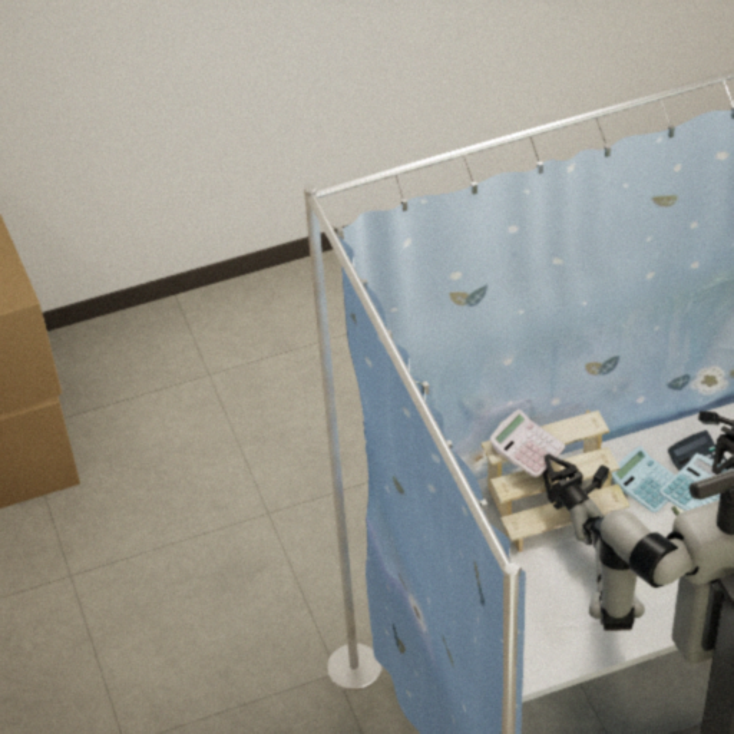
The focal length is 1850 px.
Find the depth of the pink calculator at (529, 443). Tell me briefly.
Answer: The camera is separated from the pink calculator at (529, 443) by 4.35 m.
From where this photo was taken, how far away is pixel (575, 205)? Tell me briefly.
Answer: The camera sees pixel (575, 205) at a depth of 4.01 m.
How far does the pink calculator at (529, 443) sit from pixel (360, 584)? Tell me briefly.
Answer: Pixel (360, 584) and the pink calculator at (529, 443) sit about 1.08 m from each other.
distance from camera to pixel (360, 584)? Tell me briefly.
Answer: Measured from the camera, pixel (360, 584) is 5.26 m away.
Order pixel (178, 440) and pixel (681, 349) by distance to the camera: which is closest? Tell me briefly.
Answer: Depth-wise, of pixel (178, 440) and pixel (681, 349), the nearer is pixel (681, 349).
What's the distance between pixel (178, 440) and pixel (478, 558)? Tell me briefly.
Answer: Measured point to point, pixel (178, 440) and pixel (478, 558) are 2.32 m apart.
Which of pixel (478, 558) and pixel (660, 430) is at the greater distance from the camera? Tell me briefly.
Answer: Comparing pixel (660, 430) and pixel (478, 558), the more distant object is pixel (660, 430).
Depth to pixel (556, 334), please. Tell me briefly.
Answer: The camera is separated from pixel (556, 334) by 4.28 m.
